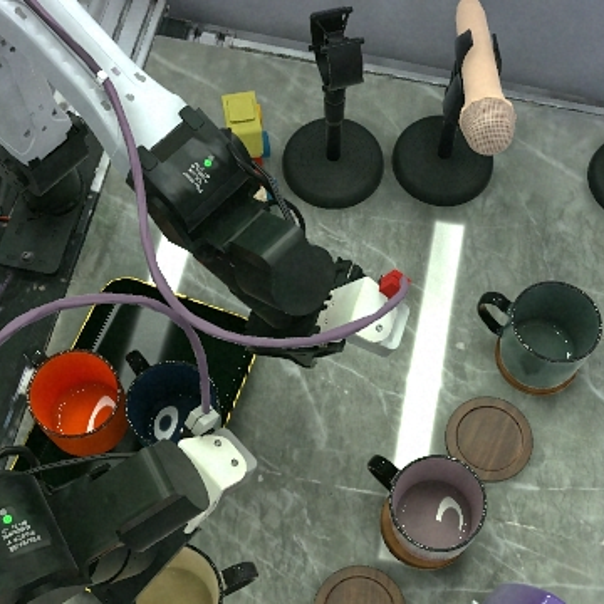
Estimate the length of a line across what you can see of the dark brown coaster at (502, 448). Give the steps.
Actual size ≈ 9.1 cm
Edge pixels: (455, 409), (525, 464)
Size in pixels = √((525 - 455)² + (464 - 409)²) = 89 px
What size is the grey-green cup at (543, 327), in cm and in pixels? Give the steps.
Actual size ≈ 10.8 cm
Edge pixels: (500, 349), (593, 302)
Size in pixels = √((593 - 500)² + (349 - 302)²) = 104 px
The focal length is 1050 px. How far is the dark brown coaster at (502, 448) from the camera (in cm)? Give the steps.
Depth = focal length · actual size / size in pixels = 1050 · 9.1 / 89 = 107.4 cm
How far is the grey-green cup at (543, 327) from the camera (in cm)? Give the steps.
Depth = focal length · actual size / size in pixels = 1050 · 10.8 / 104 = 109.0 cm
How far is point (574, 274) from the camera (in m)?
1.174
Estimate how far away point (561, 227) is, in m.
1.197
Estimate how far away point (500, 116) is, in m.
0.900
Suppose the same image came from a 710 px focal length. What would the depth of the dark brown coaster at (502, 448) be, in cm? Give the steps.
Depth = focal length · actual size / size in pixels = 710 · 9.1 / 89 = 72.6 cm
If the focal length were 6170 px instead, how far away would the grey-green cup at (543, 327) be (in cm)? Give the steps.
Depth = focal length · actual size / size in pixels = 6170 · 10.8 / 104 = 640.7 cm
